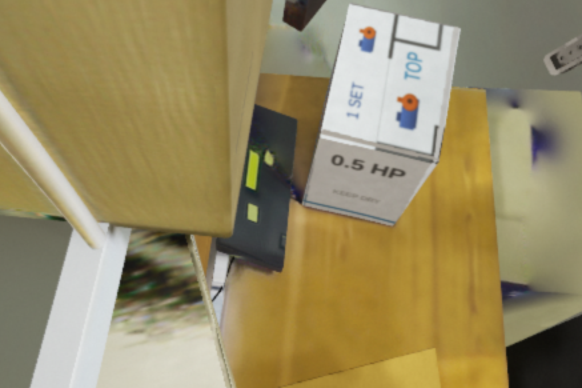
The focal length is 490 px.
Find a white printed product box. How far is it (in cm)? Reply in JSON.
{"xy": [385, 128], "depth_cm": 78.3}
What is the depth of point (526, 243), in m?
1.138
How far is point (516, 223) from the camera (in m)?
1.160
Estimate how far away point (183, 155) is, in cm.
20.4
